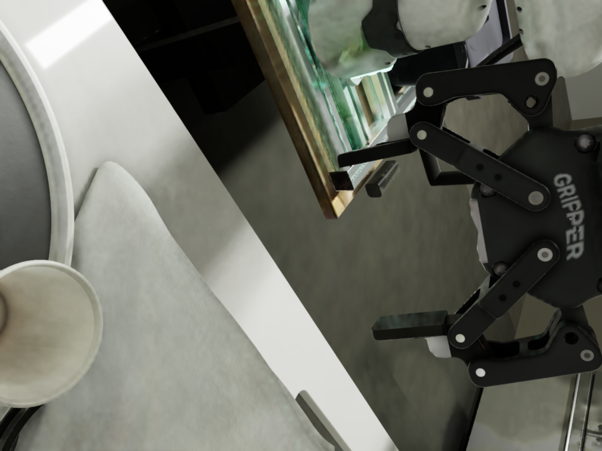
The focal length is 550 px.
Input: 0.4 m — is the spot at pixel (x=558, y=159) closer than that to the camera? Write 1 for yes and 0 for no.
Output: 1
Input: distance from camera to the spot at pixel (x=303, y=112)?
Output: 0.899 m
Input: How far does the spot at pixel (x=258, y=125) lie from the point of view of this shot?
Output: 1.995 m
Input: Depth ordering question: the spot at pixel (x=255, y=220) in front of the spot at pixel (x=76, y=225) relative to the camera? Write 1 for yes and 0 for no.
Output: 0
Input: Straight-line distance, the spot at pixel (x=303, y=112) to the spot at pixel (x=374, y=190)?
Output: 0.211 m
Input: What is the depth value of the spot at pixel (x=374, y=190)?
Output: 1.012 m
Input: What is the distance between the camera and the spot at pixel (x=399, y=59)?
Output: 1.071 m
